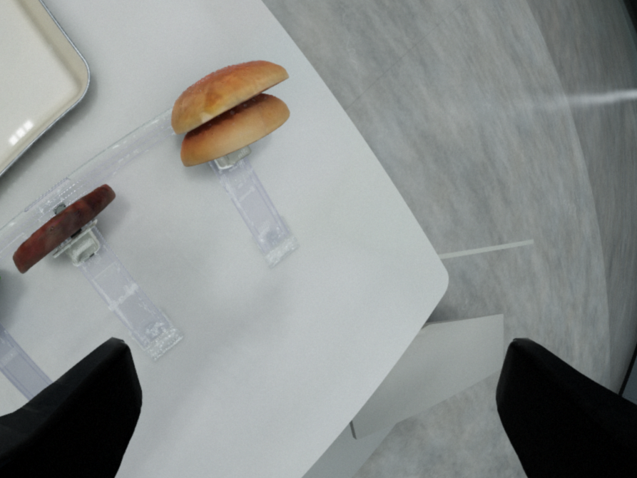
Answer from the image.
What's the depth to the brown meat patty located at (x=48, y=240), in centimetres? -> about 18.2 centimetres
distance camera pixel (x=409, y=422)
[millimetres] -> about 1695 millimetres
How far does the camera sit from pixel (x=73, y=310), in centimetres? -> about 27.2 centimetres
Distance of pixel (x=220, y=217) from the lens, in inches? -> about 13.2 inches
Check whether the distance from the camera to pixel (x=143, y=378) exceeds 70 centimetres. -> nope
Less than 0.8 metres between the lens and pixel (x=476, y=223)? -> nope
